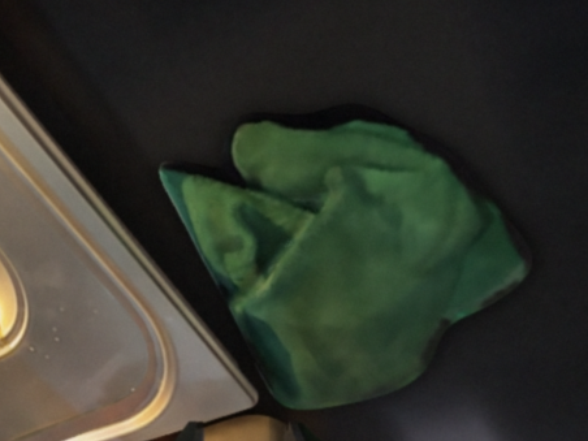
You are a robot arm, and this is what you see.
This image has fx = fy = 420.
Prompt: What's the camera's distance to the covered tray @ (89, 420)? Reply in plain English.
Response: 26.1 cm from the camera.

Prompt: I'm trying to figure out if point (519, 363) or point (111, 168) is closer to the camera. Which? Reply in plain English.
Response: Point (111, 168), by the look of it.

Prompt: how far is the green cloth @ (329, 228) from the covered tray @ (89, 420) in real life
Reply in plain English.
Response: Estimated: 21.0 cm.

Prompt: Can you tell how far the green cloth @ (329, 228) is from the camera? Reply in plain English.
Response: About 21.7 cm.

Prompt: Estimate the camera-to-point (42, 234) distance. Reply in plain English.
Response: Maybe 20.0 cm.

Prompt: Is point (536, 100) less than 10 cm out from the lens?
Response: no

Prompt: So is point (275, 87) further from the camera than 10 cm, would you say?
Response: yes

